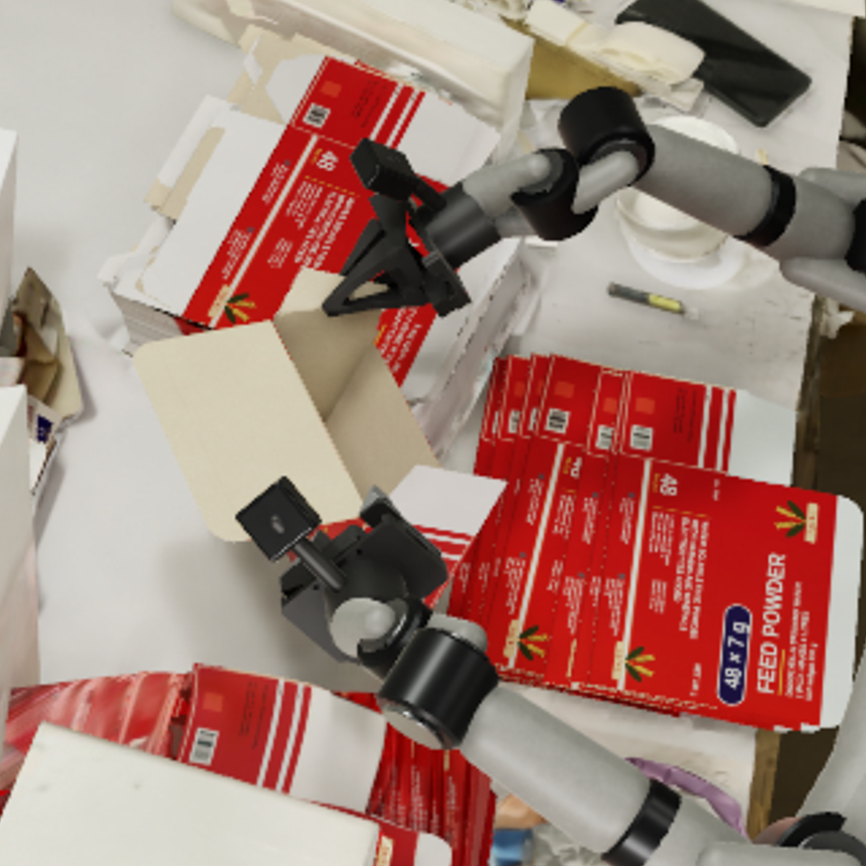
1. For my lab report, what is the width of the red carton seen at (x=702, y=569)? Report lengths in metres. Answer in JSON.
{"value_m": 0.21}
